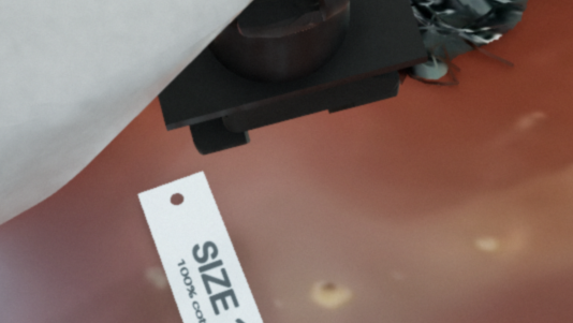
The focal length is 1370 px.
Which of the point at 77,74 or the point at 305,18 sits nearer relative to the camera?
the point at 77,74

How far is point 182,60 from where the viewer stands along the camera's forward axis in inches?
12.03

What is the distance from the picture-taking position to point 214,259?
64.2 centimetres

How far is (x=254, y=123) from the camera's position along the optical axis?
0.534 meters

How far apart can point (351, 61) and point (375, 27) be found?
17 millimetres

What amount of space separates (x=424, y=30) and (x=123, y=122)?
397mm

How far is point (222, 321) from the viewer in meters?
0.623

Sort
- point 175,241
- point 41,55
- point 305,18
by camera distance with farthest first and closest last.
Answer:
point 175,241
point 305,18
point 41,55

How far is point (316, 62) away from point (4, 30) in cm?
24.0

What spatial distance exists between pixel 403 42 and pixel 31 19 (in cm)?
25.6

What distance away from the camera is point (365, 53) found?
1.694ft

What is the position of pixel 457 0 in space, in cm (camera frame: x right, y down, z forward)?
(8.9, -8.4, 71.2)

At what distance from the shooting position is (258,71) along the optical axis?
0.504 metres

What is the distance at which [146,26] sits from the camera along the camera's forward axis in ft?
0.967

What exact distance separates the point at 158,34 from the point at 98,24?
0.014 m

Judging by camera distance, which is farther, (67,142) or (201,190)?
(201,190)

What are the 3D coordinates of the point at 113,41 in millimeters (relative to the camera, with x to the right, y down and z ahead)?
(-37, -25, 289)

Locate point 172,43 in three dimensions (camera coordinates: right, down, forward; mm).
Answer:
(-25, -26, 299)

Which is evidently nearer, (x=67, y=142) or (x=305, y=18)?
(x=67, y=142)

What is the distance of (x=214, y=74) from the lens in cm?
51.6

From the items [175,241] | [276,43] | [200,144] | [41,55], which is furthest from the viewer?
[175,241]

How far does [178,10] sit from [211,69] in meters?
0.216

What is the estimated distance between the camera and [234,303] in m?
0.628
